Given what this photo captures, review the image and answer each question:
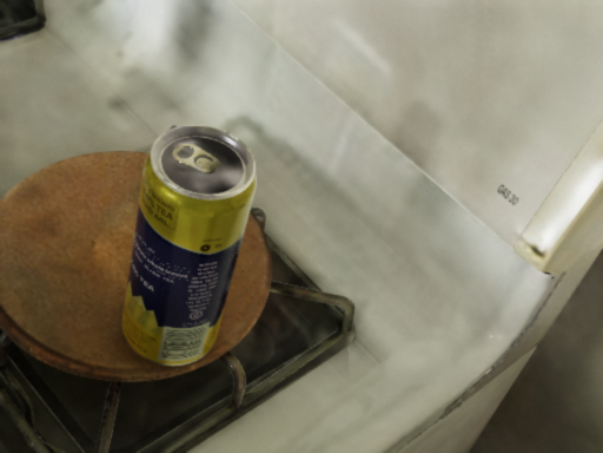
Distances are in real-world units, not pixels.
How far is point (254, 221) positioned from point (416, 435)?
181 millimetres

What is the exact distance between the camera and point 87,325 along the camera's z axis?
22.82 inches

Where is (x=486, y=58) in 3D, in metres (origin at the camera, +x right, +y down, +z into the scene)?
(0.108, -0.098, 0.567)

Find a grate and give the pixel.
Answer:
(348, 323)

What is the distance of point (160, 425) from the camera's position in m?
0.620

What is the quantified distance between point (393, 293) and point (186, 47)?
0.908ft

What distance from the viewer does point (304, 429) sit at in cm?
61.7

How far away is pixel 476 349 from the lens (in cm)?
66.4

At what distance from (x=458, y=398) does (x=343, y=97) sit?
21.9 centimetres

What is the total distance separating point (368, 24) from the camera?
61.5 centimetres

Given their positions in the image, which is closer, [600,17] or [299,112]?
[600,17]

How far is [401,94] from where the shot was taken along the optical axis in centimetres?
60.8

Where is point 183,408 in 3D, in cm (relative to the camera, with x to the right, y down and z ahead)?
(-7.7, 11.8, 63.2)

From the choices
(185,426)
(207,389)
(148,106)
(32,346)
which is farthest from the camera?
(148,106)

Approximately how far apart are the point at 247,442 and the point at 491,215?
20.5cm

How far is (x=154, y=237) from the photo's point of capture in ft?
1.616

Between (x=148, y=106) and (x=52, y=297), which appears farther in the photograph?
(x=148, y=106)

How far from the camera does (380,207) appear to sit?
71.3 centimetres
